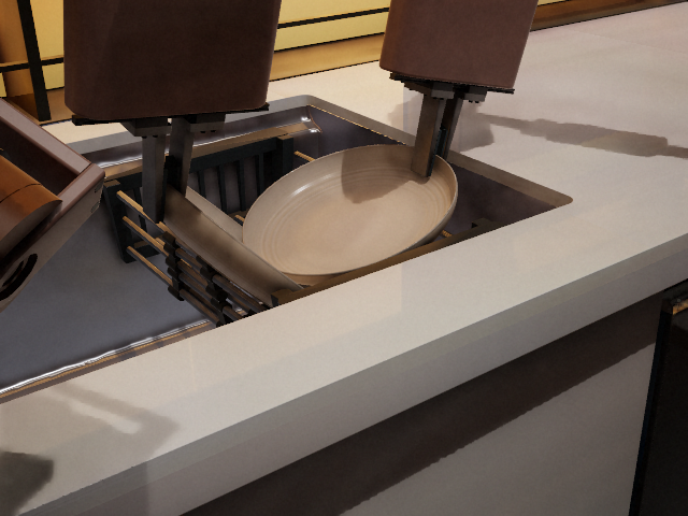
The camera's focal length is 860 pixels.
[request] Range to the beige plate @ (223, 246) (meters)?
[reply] The range from the camera to the beige plate @ (223, 246) is 0.606 m.
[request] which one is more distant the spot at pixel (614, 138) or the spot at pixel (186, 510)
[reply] Of the spot at pixel (614, 138) and the spot at pixel (186, 510), the more remote from the camera is the spot at pixel (614, 138).
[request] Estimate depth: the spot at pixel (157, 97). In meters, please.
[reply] The spot at pixel (157, 97) lies at roughly 0.564 m from the camera.
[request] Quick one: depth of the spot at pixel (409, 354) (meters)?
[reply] The spot at pixel (409, 354) has a depth from the camera of 0.500 m.
